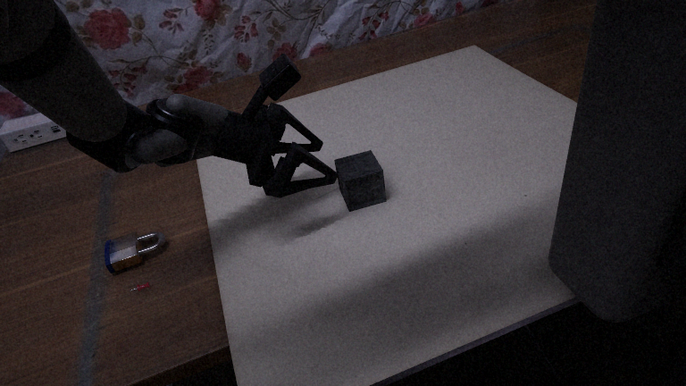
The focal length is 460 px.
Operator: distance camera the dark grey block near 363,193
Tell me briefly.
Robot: Looks like 615 millimetres.
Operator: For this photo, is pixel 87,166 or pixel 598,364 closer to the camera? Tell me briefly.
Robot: Going with pixel 87,166.
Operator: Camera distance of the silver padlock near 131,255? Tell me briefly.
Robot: Its depth is about 606 millimetres.
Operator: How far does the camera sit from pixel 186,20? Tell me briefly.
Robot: Depth: 959 millimetres.
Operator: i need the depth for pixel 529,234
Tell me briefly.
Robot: The depth is 548 millimetres.
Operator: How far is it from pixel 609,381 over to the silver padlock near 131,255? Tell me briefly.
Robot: I get 1288 millimetres.
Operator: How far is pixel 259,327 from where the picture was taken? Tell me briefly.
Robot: Roughly 496 millimetres.
